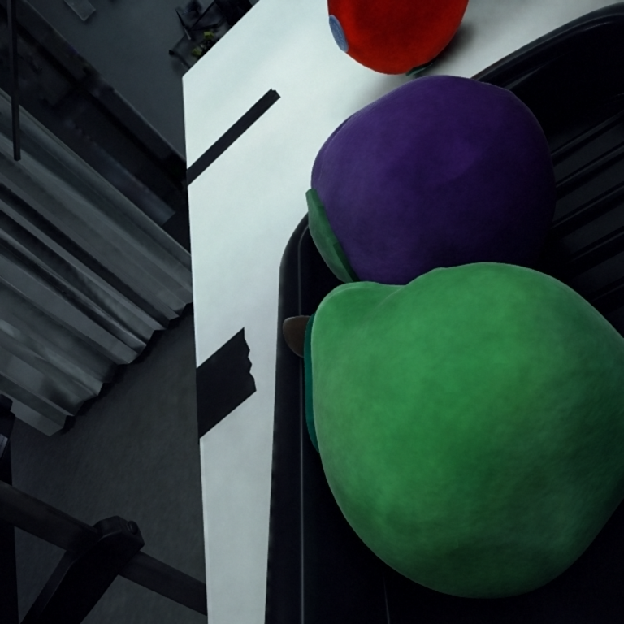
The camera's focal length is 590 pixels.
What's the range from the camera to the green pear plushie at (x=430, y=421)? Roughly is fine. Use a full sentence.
From the lens, the green pear plushie at (x=430, y=421) is about 9 centimeters away.
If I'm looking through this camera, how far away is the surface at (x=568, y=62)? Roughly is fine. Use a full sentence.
Judging by eye, the surface at (x=568, y=62) is 20 centimeters from the camera.
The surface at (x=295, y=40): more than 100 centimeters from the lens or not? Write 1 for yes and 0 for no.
0
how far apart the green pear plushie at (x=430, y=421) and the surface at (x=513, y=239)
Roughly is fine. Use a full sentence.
The actual distance between the green pear plushie at (x=430, y=421) and the surface at (x=513, y=239) is close to 7 centimeters.
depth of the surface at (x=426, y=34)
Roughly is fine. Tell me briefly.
The surface at (x=426, y=34) is at a depth of 30 centimeters.
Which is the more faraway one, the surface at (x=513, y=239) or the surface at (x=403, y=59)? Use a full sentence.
Of the surface at (x=513, y=239) and the surface at (x=403, y=59), the one with the larger depth is the surface at (x=403, y=59).
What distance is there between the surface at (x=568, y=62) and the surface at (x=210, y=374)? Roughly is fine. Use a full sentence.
A straight line from the surface at (x=568, y=62) to the surface at (x=210, y=374) would be 19 centimeters long.
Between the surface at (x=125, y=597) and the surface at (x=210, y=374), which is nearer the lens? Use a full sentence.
Of the surface at (x=210, y=374) and the surface at (x=125, y=597), the shallower in depth is the surface at (x=210, y=374).
